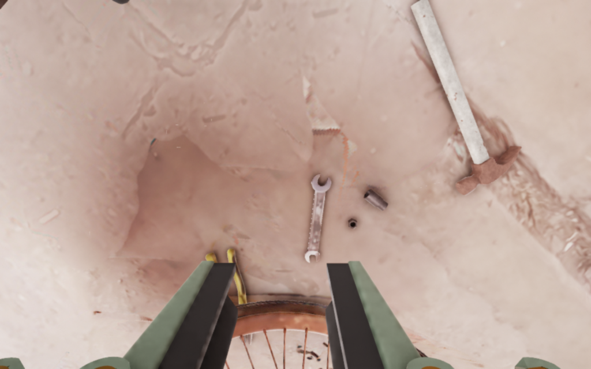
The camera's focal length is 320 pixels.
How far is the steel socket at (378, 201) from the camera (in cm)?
52.5
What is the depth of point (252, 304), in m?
0.56
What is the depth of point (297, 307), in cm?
57.2
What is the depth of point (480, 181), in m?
0.54
